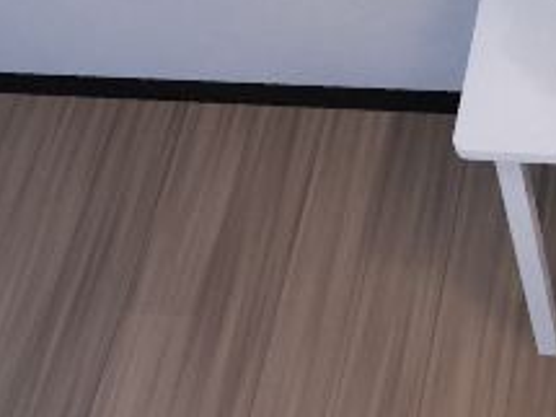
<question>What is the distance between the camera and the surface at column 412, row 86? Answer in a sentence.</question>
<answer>The distance from the camera to the surface at column 412, row 86 is 3.21 metres.</answer>
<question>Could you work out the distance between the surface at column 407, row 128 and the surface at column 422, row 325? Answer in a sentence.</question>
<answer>Between the surface at column 407, row 128 and the surface at column 422, row 325, the distance is 0.48 metres.</answer>
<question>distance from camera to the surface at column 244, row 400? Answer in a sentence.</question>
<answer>The photo places the surface at column 244, row 400 at a depth of 3.00 metres.</answer>
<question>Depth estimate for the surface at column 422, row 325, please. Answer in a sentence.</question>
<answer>Relative to the camera, the surface at column 422, row 325 sits at a depth of 2.99 metres.</answer>
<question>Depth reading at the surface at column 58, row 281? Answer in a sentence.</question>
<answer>The distance between the lens and the surface at column 58, row 281 is 3.26 metres.</answer>
